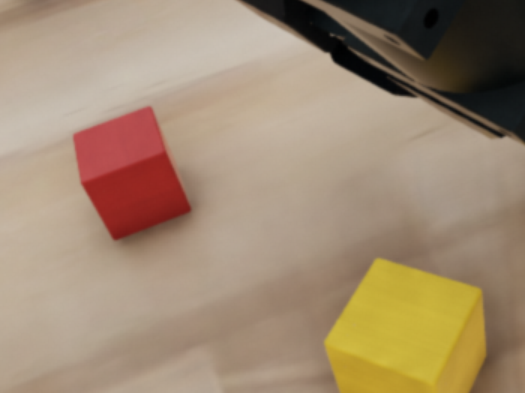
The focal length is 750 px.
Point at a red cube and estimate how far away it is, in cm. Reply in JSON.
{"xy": [111, 176], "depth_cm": 25.2}
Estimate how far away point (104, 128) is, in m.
0.27
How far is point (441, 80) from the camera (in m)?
0.14
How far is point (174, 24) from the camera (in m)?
0.37
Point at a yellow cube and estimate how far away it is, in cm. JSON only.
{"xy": [423, 323], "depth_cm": 18.3}
